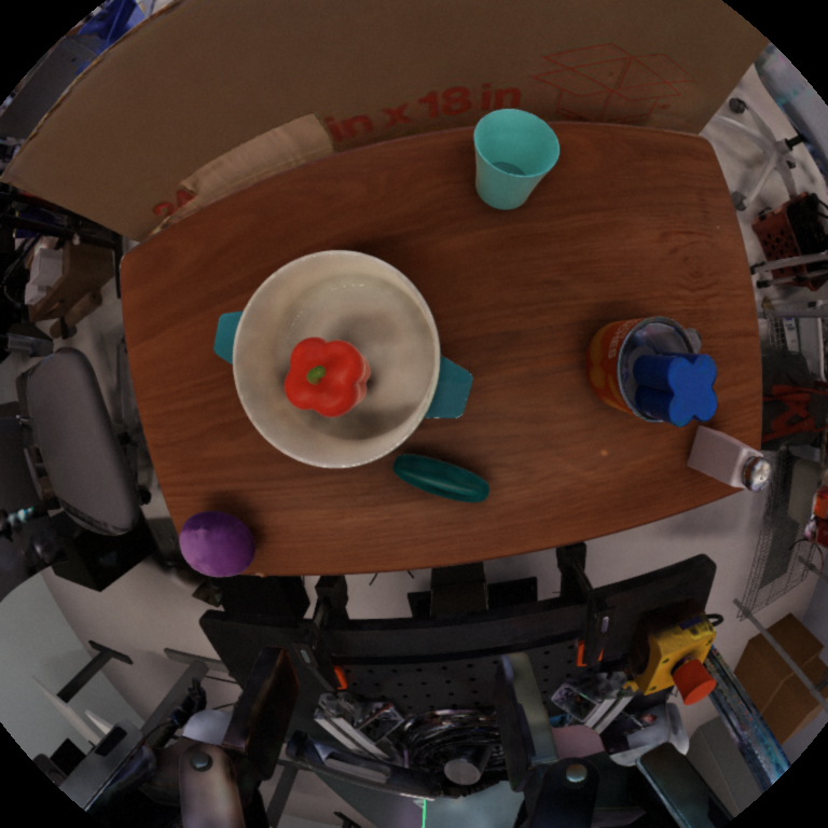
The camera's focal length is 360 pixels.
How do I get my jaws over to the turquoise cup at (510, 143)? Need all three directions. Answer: Right by 0.069 m, then up by 0.230 m, then forward by 0.137 m
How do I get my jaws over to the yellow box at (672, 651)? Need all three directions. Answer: Right by 0.249 m, then down by 0.170 m, then forward by 0.099 m
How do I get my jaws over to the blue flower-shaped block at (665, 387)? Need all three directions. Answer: Right by 0.136 m, then up by 0.075 m, then forward by 0.079 m
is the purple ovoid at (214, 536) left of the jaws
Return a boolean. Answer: True
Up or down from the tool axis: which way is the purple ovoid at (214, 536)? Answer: Down
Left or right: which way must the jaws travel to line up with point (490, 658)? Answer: Right
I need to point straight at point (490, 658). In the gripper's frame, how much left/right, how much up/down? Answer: Right by 0.079 m, then down by 0.194 m
